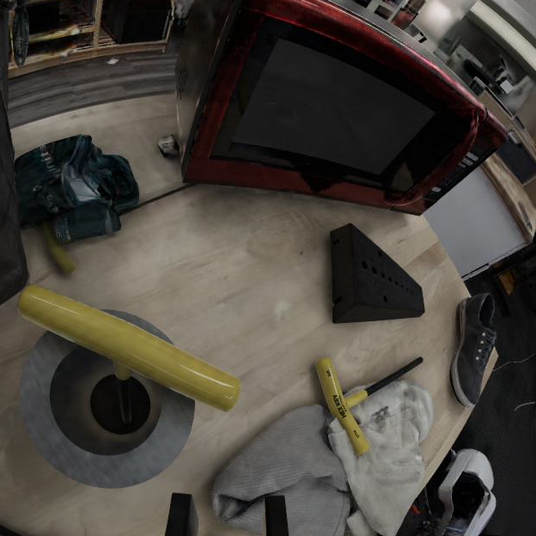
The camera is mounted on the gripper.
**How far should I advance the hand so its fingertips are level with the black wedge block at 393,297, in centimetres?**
About 33.8 centimetres

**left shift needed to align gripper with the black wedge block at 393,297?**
No

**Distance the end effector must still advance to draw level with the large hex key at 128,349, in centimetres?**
About 5.5 centimetres

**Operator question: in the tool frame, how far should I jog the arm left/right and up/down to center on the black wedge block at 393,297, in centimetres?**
Right by 22.3 centimetres, down by 3.6 centimetres

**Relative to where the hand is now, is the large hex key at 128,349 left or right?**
Left

